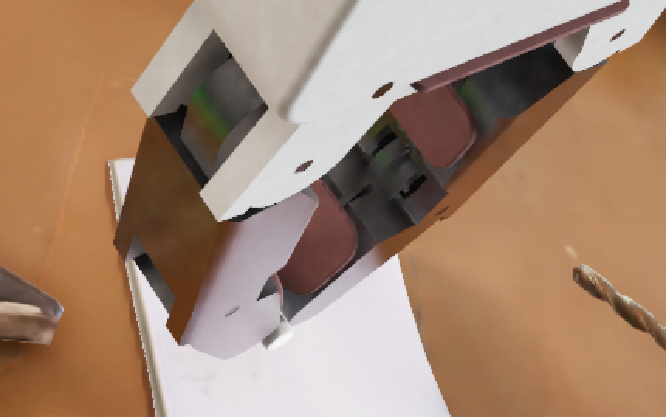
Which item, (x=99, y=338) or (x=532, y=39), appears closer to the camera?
(x=532, y=39)

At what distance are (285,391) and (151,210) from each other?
147mm

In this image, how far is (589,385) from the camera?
0.515 meters

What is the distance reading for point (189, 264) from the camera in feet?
1.079

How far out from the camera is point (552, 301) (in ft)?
1.745

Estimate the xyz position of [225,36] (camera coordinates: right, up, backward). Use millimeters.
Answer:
(-20, 32, -258)

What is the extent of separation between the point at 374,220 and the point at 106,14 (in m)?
0.179

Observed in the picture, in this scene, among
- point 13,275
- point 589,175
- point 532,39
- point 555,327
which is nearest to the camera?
point 532,39

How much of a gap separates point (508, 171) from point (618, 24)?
219 millimetres

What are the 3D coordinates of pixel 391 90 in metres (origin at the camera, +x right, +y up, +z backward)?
(0.012, 0.024, -0.277)

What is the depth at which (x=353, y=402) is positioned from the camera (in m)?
0.472

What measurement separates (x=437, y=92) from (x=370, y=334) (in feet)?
0.457

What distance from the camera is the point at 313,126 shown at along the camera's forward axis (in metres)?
0.274

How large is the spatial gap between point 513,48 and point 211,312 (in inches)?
4.14

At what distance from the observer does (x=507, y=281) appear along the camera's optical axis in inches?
20.85

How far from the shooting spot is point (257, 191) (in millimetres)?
288

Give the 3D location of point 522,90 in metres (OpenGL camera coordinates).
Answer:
(0.050, 0.031, -0.366)

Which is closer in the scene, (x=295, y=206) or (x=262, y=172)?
(x=262, y=172)

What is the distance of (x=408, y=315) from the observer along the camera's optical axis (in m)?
0.502

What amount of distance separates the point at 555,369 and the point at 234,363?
0.416 ft

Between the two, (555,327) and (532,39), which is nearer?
(532,39)

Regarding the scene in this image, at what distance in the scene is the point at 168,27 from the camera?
54.0 cm

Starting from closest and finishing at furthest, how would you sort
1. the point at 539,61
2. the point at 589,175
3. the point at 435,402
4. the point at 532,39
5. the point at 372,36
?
the point at 372,36
the point at 532,39
the point at 539,61
the point at 435,402
the point at 589,175
